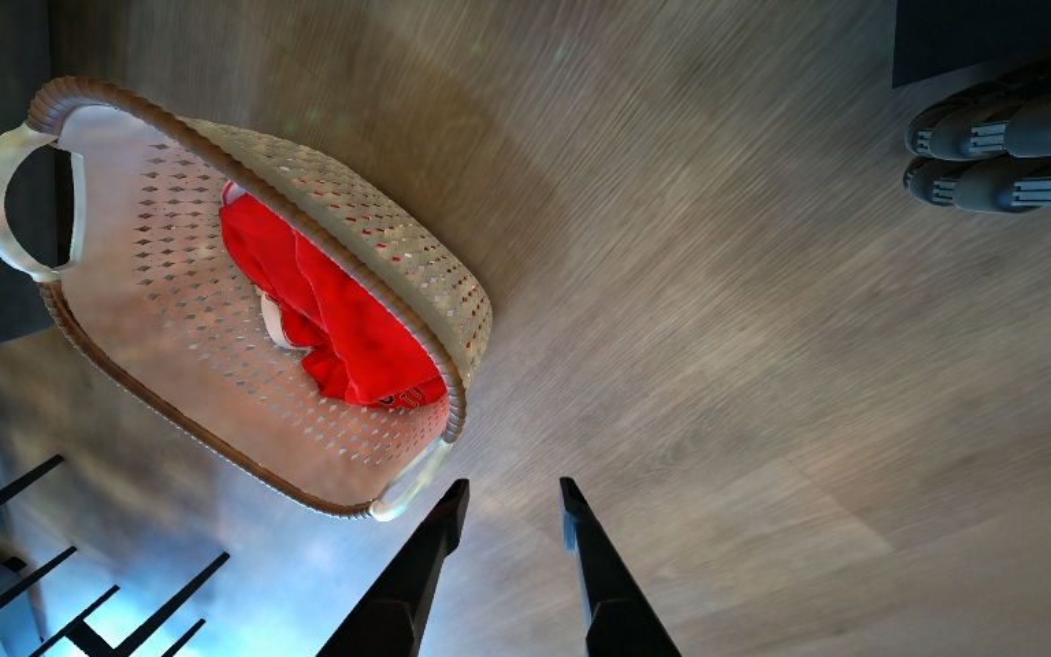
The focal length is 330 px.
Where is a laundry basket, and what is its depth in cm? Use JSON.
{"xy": [119, 137], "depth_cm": 19.8}
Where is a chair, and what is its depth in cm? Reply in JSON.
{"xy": [141, 630], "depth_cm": 59.6}
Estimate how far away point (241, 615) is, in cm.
85.0
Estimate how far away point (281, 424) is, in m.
0.304
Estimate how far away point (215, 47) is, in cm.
28.2
